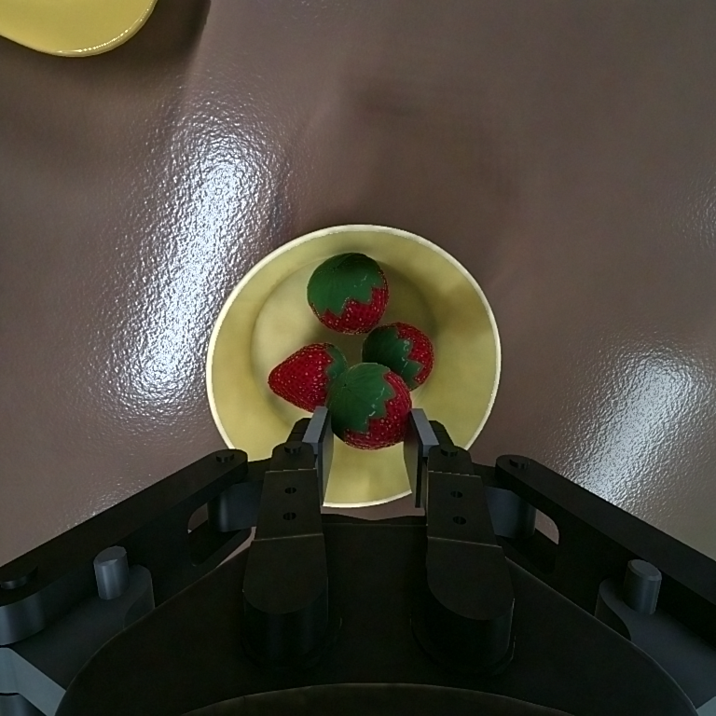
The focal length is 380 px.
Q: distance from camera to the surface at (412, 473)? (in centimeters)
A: 13.0 centimeters
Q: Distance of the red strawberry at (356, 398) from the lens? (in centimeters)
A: 14.0 centimeters
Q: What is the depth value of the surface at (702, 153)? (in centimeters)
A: 19.9 centimeters
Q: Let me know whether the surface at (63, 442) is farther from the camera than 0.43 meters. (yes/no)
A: No
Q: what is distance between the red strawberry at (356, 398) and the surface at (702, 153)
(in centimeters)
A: 22.5 centimeters
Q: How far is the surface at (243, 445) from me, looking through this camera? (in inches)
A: 6.2 inches
